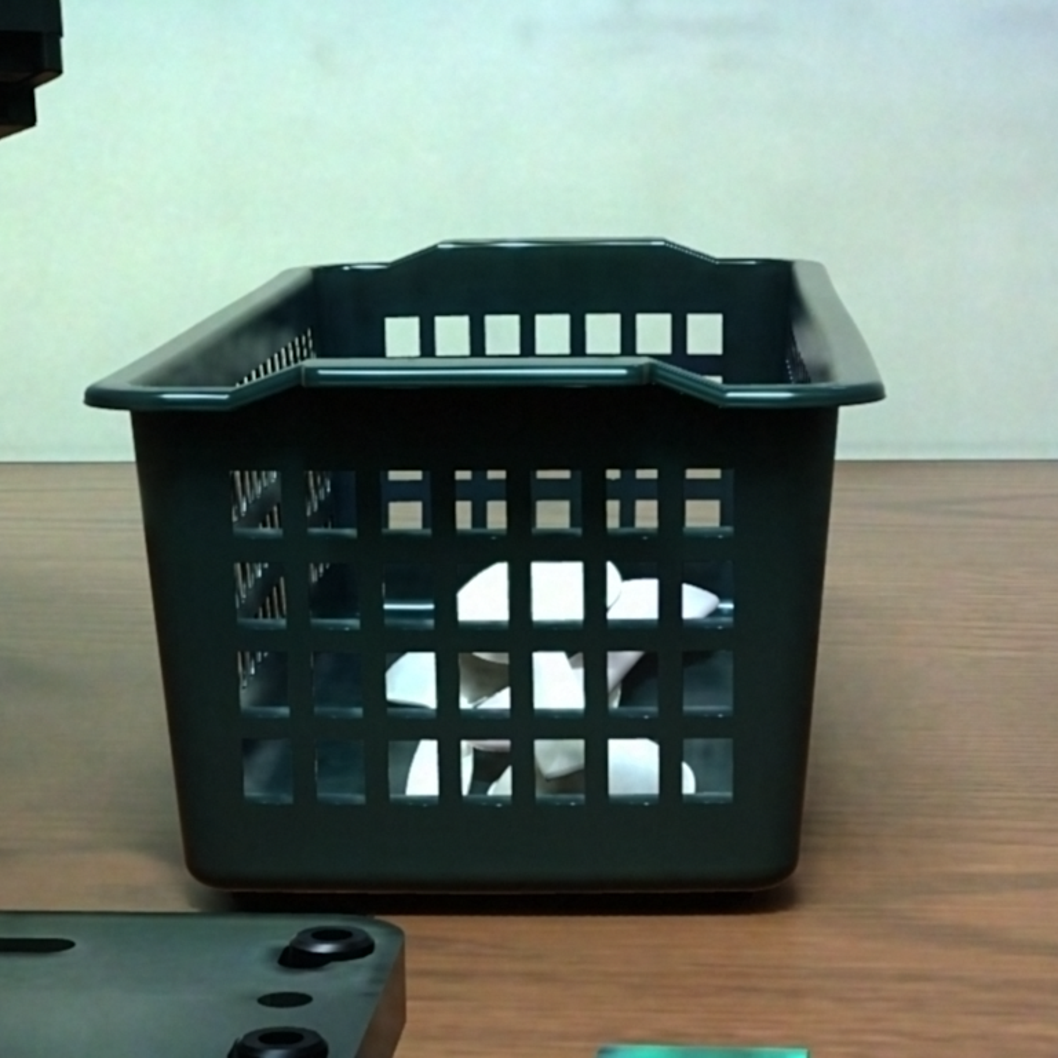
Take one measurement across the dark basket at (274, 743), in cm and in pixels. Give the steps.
Physical span ≈ 10.8 cm
Edges: (149, 568), (824, 568)
Apparent span = 824 − 149 = 675 px
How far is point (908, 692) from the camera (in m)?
0.735
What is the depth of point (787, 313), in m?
0.796
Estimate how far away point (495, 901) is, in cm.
56.6
